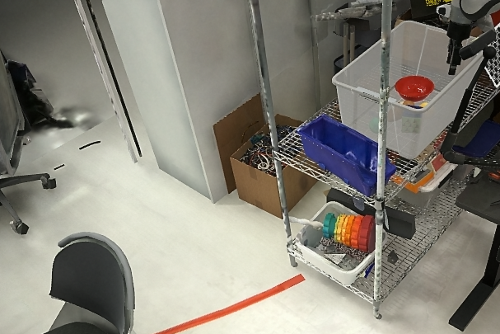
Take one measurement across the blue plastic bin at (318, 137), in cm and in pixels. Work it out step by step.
Physical size ≈ 17.5 cm
Opposite edges: (330, 171), (355, 130)
Size in the image = √((355 - 330)² + (171 - 130)²) = 48 px
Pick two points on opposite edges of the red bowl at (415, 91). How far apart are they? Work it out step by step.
Physical size ≈ 15.4 cm
Opposite edges: (395, 89), (433, 89)
Size in the image = 433 - 395 = 38 px
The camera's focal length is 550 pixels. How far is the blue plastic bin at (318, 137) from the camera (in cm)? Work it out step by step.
Depth = focal length · physical size / size in the image = 550 · 17.5 / 48 = 200.5 cm
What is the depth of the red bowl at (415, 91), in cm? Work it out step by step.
Depth = focal length · physical size / size in the image = 550 · 15.4 / 38 = 222.9 cm
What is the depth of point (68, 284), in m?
1.909
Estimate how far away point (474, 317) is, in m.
2.343
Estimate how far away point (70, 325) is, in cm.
199.3
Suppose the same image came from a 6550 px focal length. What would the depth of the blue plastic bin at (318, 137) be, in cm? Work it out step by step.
Depth = focal length · physical size / size in the image = 6550 · 17.5 / 48 = 2388.0 cm
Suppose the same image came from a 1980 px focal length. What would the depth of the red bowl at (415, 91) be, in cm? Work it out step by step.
Depth = focal length · physical size / size in the image = 1980 · 15.4 / 38 = 802.4 cm
